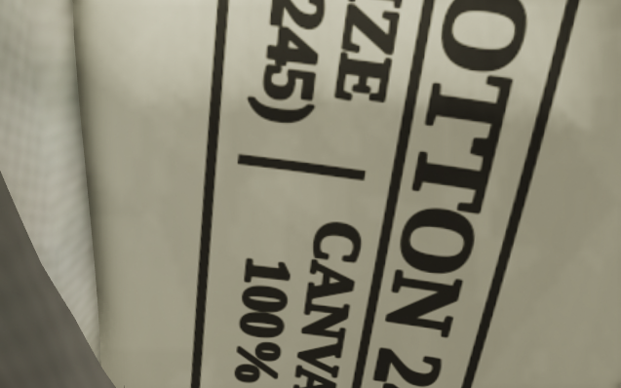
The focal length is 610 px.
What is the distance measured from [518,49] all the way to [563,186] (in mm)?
13

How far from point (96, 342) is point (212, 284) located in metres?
0.014

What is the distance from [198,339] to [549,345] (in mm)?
36

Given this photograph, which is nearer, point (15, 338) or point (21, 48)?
point (15, 338)

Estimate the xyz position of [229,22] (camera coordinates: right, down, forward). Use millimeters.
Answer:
(-7, -15, 54)

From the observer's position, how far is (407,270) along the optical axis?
0.200ft

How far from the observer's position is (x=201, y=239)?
0.199 ft

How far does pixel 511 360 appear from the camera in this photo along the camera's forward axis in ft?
0.209

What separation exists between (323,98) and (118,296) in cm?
2.9

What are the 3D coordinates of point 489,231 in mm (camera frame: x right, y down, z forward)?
(17, 4, 59)

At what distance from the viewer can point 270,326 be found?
0.064 metres

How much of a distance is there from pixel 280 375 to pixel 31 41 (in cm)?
4.2

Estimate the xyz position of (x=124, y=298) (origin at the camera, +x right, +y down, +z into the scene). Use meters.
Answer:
(-0.019, 0.011, 0.063)

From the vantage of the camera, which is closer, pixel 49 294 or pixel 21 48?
pixel 49 294

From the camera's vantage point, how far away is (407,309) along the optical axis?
0.063m

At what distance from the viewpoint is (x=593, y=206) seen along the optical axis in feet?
0.184

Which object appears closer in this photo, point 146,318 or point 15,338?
point 15,338

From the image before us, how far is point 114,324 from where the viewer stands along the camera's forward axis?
64 mm

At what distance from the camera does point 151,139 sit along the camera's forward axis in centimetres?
5.7

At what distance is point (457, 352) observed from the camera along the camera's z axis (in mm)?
64
